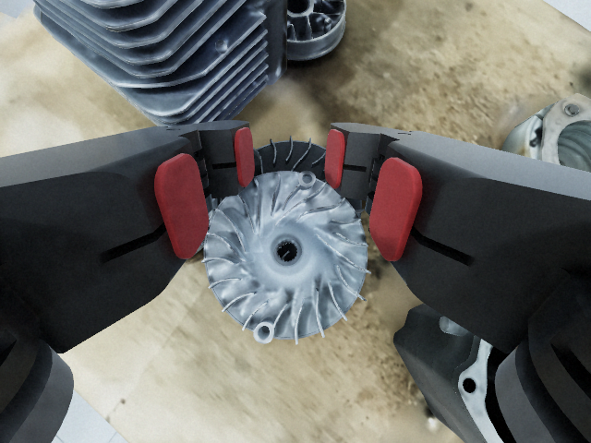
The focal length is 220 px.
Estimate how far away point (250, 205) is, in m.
0.170
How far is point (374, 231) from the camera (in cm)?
8.9
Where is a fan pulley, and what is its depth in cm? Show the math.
Position in the image: (259, 273)
Opposite edges: (222, 306), (354, 209)
Size in the image = sqrt((354 - 222)^2 + (306 - 209)^2) = 164 px
Real size ≈ 12.2 cm
Distance from the camera = focal length * real size / size in the image = 220 * 12.2 / 164 = 16.4 cm
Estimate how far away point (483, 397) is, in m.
0.120
